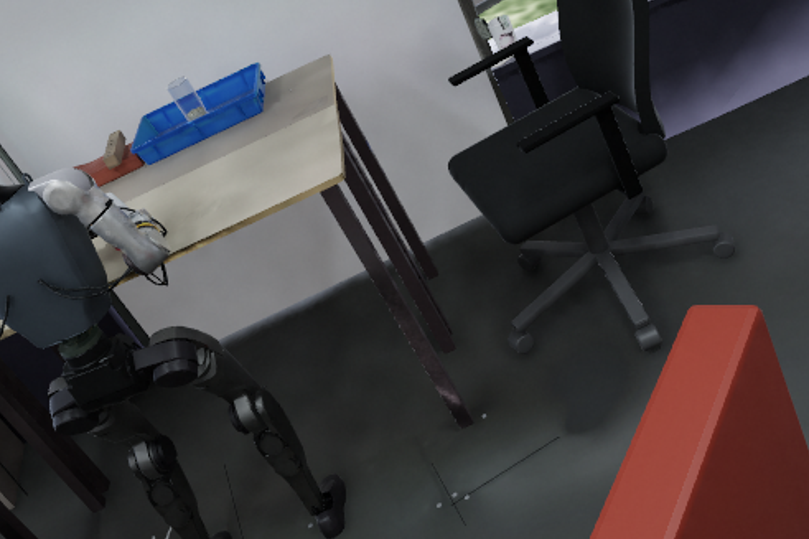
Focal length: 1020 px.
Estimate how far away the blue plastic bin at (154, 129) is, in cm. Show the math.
Real size ≈ 37.9 cm
Opposite edges: (132, 147), (265, 84)
Size in the image = √((265 - 132)² + (147 - 84)²) = 147 px
Depth = focal length · real size / size in the image = 1020 · 37.9 / 147 = 263.0 cm
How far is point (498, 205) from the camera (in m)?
2.412
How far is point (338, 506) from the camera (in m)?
2.469
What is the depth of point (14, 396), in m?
2.747
